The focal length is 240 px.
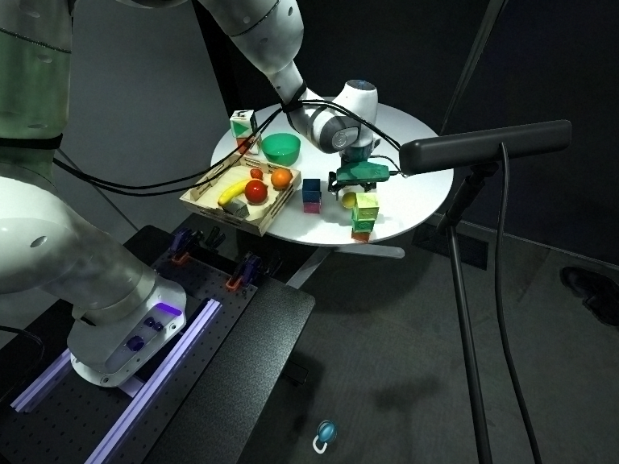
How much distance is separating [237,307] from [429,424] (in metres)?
1.044

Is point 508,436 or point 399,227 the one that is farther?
point 508,436

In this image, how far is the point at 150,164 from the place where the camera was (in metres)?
1.465

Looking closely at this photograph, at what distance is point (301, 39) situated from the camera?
0.381 m

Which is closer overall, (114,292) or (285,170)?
(114,292)

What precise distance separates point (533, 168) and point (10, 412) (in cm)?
206.1

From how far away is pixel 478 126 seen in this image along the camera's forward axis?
1225 millimetres

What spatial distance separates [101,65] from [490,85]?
1747mm

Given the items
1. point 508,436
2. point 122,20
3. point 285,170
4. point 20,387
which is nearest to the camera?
point 20,387

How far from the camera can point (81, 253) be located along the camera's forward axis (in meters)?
0.319

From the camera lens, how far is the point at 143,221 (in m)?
1.545

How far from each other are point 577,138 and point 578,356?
1082 millimetres

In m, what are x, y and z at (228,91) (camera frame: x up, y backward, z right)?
(1.013, -1.803, -0.562)

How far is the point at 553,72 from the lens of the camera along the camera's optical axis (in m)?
0.957

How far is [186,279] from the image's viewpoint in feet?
2.182

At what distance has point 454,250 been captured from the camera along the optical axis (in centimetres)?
27.9

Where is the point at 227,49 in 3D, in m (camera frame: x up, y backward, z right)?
(1.226, -1.680, -0.529)
